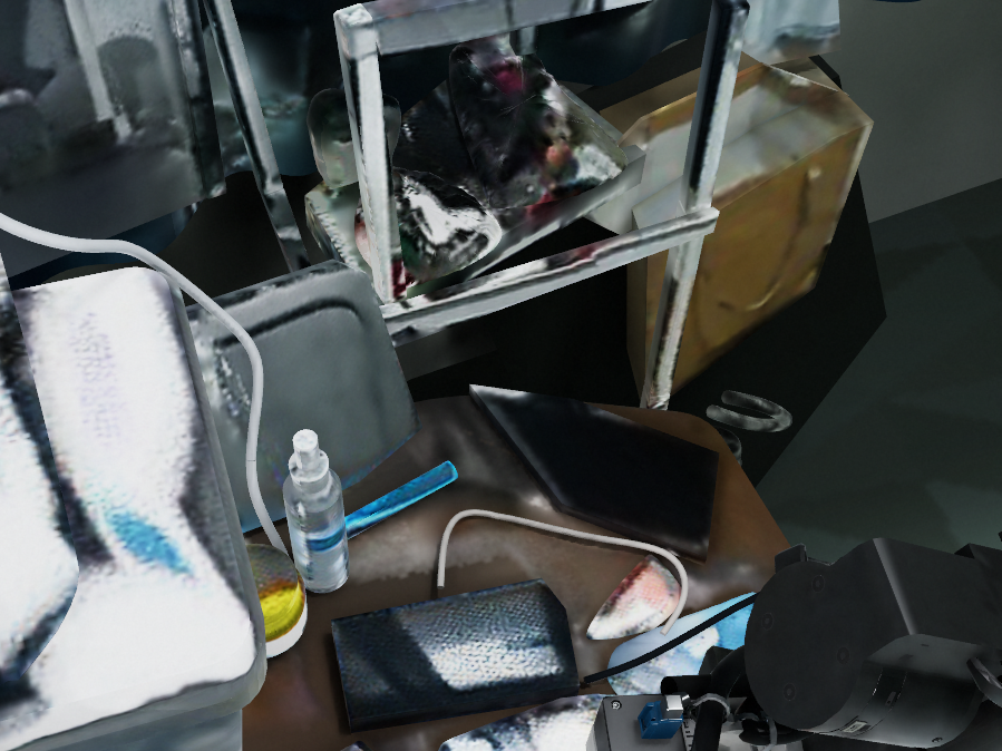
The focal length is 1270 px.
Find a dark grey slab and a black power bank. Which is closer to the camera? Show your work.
Dark grey slab: at (576, 465), depth ≈ 74.6 cm
Black power bank: at (470, 634), depth ≈ 66.9 cm
Comparison: 66.9 < 74.6
Closer to the camera: black power bank
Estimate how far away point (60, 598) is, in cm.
46.4
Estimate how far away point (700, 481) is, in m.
0.738
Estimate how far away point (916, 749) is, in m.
0.472
